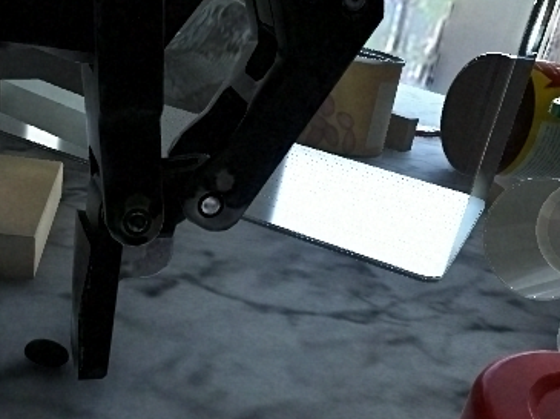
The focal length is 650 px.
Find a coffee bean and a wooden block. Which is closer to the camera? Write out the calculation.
Coffee bean: at (45, 356), depth ≈ 15.7 cm
Wooden block: at (28, 214), depth ≈ 20.6 cm
Compare the depths: 15.7 < 20.6
Closer to the camera: coffee bean
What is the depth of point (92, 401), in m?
0.151
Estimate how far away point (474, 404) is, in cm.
8.2
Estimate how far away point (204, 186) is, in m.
0.134
